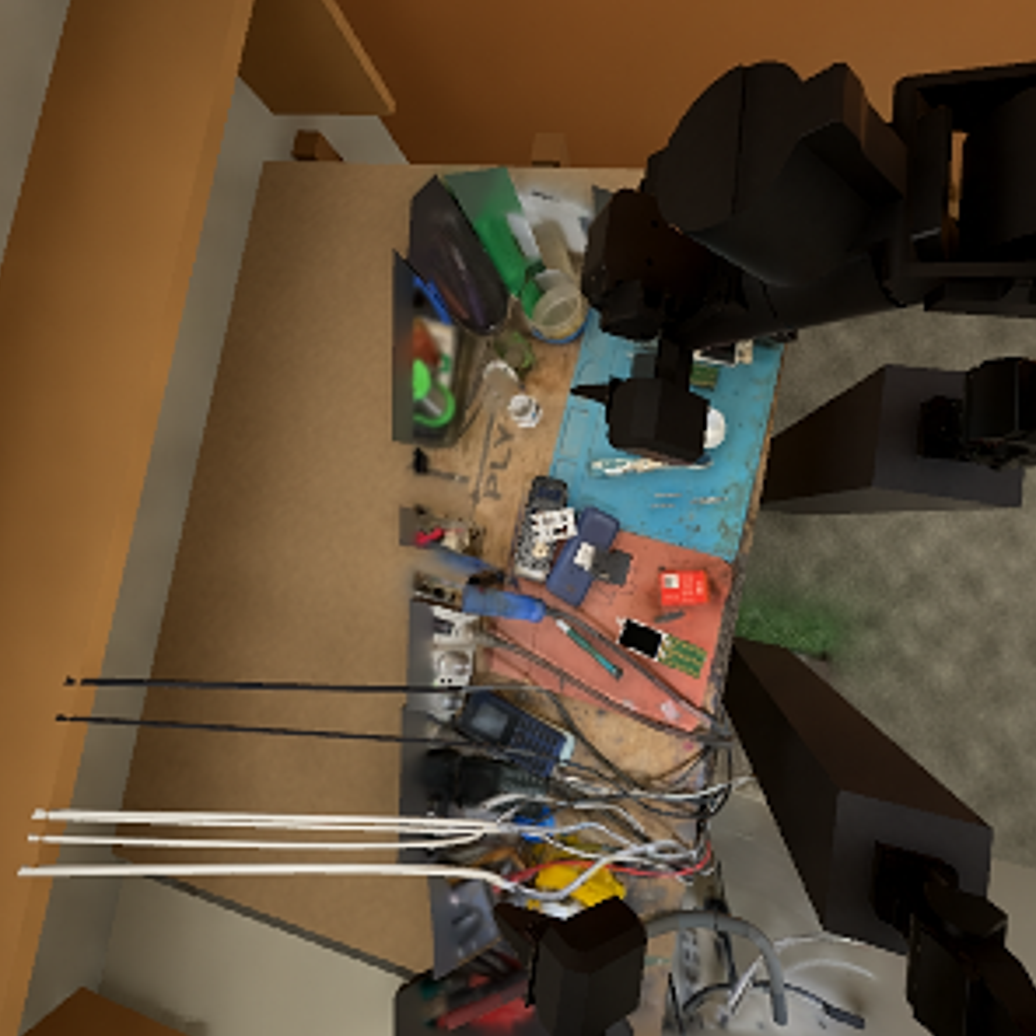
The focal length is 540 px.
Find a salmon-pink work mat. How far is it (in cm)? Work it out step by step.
Location: (645, 589)
Edge pixels: (504, 584), (716, 633)
Size in pixels = √((716 − 504)² + (633 − 584)²) = 218 px
Real size ≈ 24.9 cm
Depth = focal length × real size ÷ size in pixels = 540 × 24.9 ÷ 218 = 61.7 cm
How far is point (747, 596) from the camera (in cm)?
133.9
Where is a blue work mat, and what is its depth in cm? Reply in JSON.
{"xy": [733, 460], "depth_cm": 61.9}
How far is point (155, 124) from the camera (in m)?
0.498
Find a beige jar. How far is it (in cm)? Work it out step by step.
Location: (544, 313)
Edge pixels: (528, 283), (577, 332)
Size in pixels = √((577 − 528)² + (332 − 283)²) = 69 px
Real size ≈ 8.4 cm
Depth = focal length × real size ÷ size in pixels = 540 × 8.4 ÷ 69 = 65.7 cm
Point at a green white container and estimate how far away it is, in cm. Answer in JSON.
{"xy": [481, 187], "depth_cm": 69.1}
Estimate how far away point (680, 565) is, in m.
0.617
